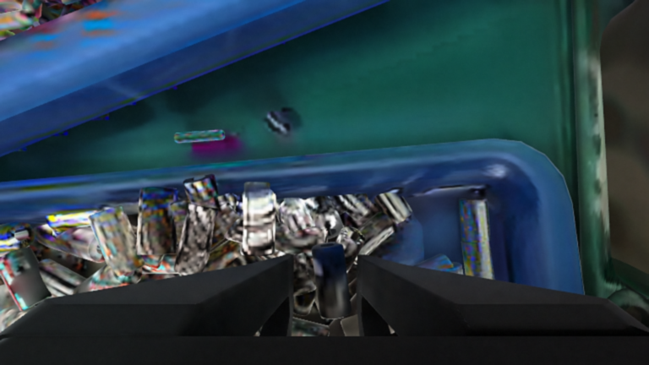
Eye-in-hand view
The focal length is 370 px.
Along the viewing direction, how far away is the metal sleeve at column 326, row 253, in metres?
Somewhere near 0.101 metres.
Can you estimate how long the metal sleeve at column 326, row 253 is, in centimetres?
I make the metal sleeve at column 326, row 253 about 2.1 centimetres.
